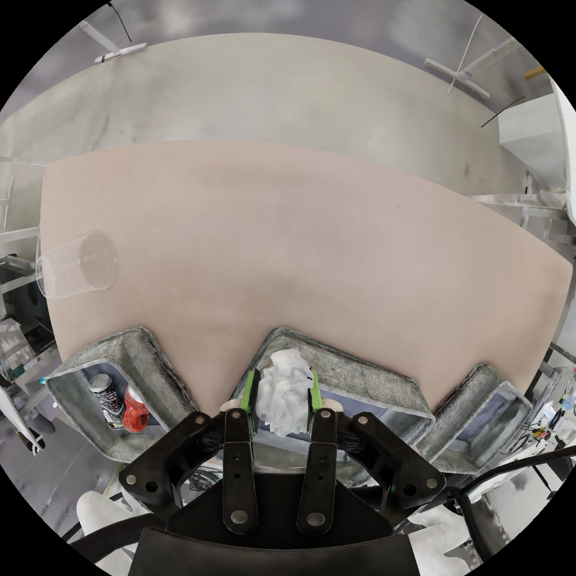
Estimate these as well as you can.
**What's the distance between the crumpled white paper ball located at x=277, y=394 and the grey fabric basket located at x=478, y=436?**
0.650 m.

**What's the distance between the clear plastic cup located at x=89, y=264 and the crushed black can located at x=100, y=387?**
0.222 m.

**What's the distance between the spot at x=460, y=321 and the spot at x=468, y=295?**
0.044 m.

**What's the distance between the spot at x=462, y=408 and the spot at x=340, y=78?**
1.470 m.

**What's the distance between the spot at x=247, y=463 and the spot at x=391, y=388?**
0.251 m.

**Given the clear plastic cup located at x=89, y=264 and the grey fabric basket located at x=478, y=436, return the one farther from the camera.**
The grey fabric basket.

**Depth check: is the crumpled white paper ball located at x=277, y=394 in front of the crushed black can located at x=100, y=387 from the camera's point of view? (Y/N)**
Y.

